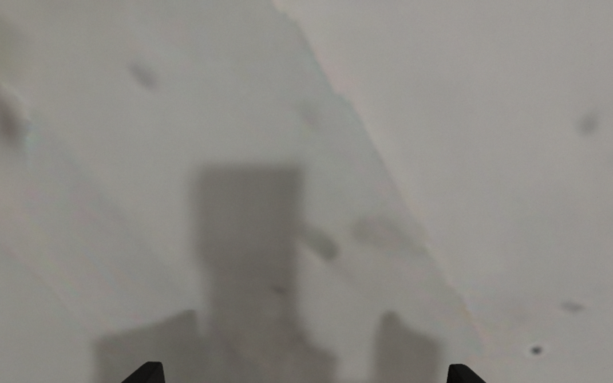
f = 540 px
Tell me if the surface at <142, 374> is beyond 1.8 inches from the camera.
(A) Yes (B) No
A
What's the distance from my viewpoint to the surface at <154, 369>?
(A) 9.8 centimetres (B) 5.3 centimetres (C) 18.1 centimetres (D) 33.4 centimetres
A
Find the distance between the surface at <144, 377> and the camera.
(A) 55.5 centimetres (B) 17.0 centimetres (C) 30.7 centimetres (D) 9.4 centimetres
D
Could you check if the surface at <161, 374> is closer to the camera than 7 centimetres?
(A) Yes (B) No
B
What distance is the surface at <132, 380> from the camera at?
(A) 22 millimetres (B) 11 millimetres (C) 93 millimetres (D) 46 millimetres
C
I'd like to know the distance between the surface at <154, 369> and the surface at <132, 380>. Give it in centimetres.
0.6 centimetres
